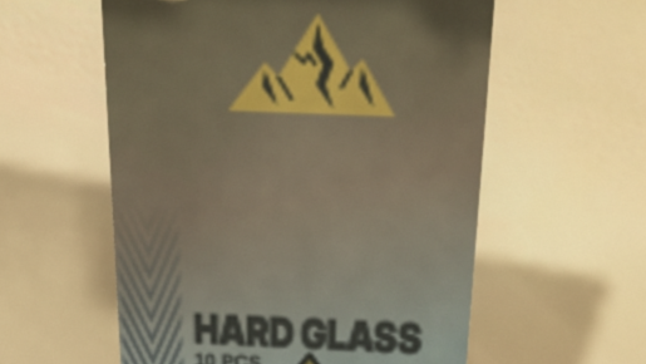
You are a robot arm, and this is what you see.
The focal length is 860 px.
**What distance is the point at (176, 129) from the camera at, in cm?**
20.9 cm.

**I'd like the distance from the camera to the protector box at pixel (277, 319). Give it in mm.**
226 mm.

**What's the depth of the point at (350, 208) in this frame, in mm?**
214 mm.

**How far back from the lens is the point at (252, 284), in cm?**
22.3 cm.

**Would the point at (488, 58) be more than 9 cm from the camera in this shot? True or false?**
True.

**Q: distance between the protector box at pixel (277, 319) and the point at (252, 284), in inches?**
0.5 in.

